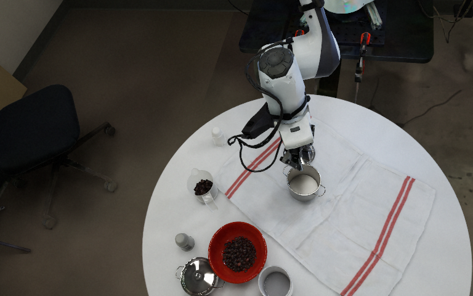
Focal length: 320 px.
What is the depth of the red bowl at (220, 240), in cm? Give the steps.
Real span ≈ 16.0 cm
Edges: (237, 221), (237, 283)
Span in pixels = 283 - 221 = 62 px
Depth = focal length · real span / span in pixels = 320 · 16.0 / 62 = 82.6 cm
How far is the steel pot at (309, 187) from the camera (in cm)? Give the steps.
Real span ≈ 9.8 cm
Edges: (288, 187), (320, 174)
Span in pixels = √((320 - 288)² + (187 - 174)²) = 35 px
Depth = focal length · real span / span in pixels = 320 · 9.8 / 35 = 89.6 cm
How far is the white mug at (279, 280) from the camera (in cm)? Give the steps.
Real span ≈ 8.1 cm
Edges: (258, 280), (291, 280)
Span in pixels = 291 - 258 = 33 px
Depth = focal length · real span / span in pixels = 320 · 8.1 / 33 = 78.5 cm
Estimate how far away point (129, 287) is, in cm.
165.6
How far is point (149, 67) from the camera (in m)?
2.388
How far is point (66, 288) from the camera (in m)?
1.714
